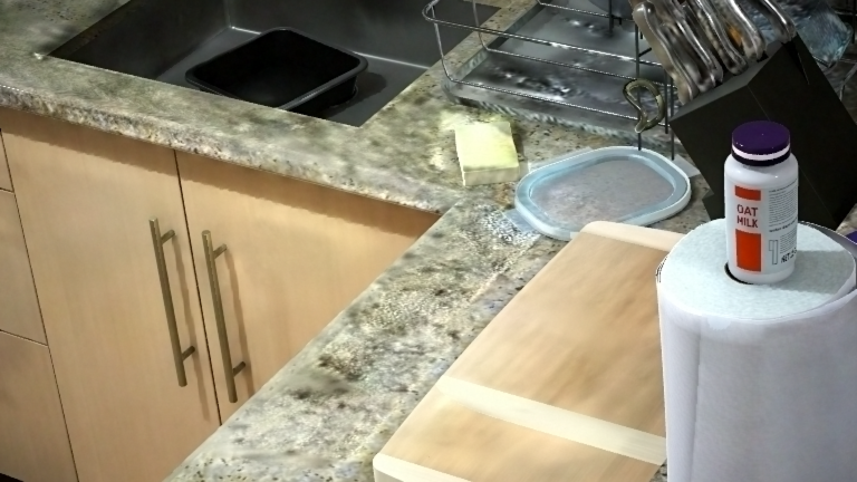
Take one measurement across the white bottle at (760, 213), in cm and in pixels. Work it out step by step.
Real size ~ 4.8 cm
Endpoints: (725, 213), (797, 213)
Size in pixels = 797 - 725 = 72 px
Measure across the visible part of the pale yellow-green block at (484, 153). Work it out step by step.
Real size ~ 6.6 cm
Endpoints: (458, 156), (515, 150)
Size in pixels = sqrt((515 - 458)**2 + (156 - 150)**2) = 57 px
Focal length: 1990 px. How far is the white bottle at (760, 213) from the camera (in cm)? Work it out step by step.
Distance = focal length * real size / size in pixels = 1990 * 4.8 / 72 = 132.7 cm
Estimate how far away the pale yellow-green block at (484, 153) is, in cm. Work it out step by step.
Distance = focal length * real size / size in pixels = 1990 * 6.6 / 57 = 230.4 cm
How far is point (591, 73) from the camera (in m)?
2.465
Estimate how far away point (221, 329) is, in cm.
259.5
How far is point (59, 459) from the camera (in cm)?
301.1
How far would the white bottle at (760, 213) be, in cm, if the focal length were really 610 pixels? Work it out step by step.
Distance = focal length * real size / size in pixels = 610 * 4.8 / 72 = 40.7 cm
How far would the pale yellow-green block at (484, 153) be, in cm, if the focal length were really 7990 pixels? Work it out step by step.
Distance = focal length * real size / size in pixels = 7990 * 6.6 / 57 = 925.2 cm
